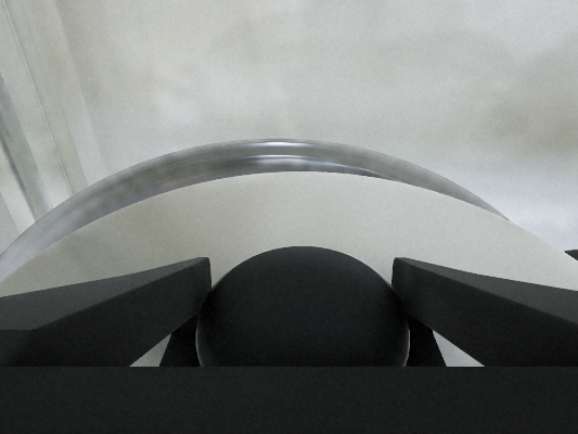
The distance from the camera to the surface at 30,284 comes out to 0.163 m.
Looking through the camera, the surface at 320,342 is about 0.096 m away.
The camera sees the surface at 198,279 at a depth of 0.106 m.
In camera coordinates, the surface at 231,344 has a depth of 0.097 m.
